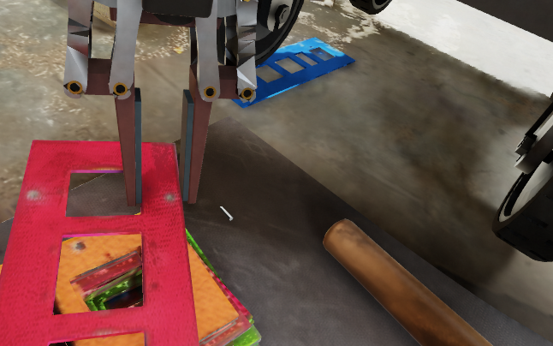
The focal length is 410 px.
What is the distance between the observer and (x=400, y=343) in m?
0.261

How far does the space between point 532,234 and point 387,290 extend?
0.148 m

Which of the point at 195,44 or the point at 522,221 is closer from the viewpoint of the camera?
the point at 195,44

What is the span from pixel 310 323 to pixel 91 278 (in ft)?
0.436

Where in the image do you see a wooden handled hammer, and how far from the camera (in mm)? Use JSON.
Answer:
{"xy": [401, 304], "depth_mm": 255}

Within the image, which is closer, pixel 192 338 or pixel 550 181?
pixel 192 338

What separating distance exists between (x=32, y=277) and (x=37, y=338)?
0.095 feet

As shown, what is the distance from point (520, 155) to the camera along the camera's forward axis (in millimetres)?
376

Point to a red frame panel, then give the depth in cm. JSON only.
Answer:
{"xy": [17, 325], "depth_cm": 16.1}

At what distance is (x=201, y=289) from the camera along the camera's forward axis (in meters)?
0.202

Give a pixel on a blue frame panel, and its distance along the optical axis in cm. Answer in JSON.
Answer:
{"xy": [300, 48], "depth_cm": 62.6}

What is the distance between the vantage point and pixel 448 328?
24.3 centimetres

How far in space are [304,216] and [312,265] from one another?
0.145 ft

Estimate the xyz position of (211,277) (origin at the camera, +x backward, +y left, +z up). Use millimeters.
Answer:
(-208, 34, -53)

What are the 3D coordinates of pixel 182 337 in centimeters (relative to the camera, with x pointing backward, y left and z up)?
(-17.5, 4.1, -7.1)

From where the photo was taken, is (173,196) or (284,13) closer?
(173,196)

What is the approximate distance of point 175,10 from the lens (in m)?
0.138

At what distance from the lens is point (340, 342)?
0.252 m

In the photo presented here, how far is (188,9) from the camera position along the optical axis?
0.139 m

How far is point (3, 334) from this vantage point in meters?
0.158
